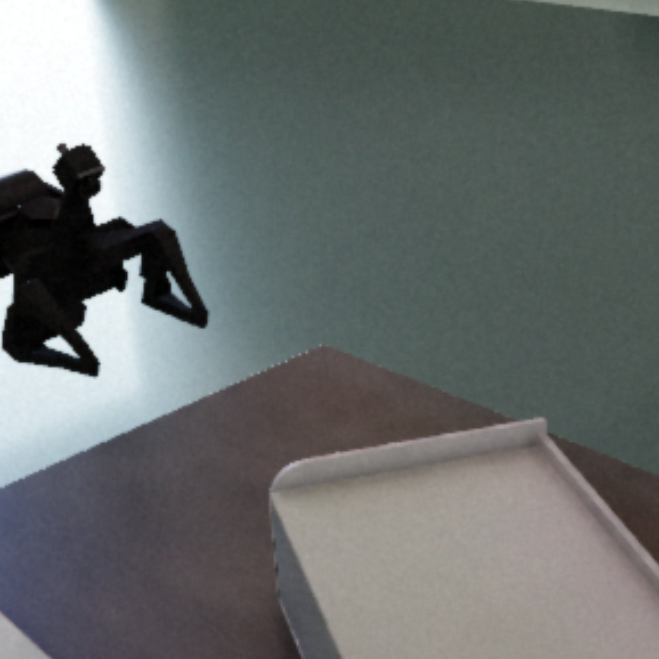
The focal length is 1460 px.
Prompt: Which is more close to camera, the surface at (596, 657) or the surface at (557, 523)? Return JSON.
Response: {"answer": "surface at (596, 657)"}

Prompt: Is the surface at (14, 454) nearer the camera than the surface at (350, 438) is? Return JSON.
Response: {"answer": false}

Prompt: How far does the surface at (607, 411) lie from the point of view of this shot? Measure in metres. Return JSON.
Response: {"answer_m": 2.51}

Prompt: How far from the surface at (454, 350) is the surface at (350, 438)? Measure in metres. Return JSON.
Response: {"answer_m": 1.88}

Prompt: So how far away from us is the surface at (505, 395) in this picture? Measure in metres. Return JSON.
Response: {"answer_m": 2.58}

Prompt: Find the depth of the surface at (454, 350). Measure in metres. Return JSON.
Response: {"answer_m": 2.77}

